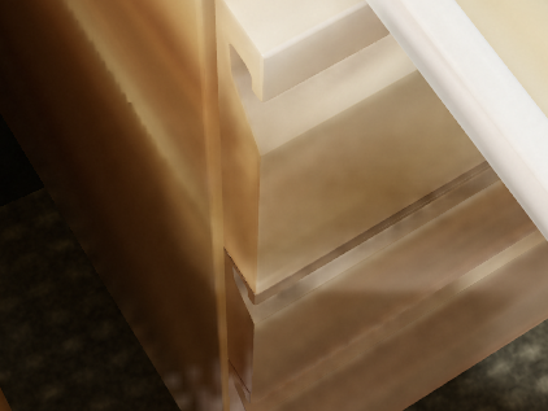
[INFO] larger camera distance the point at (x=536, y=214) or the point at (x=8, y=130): point at (x=8, y=130)
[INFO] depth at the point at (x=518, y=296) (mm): 696
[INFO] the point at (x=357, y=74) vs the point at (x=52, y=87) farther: point at (x=52, y=87)
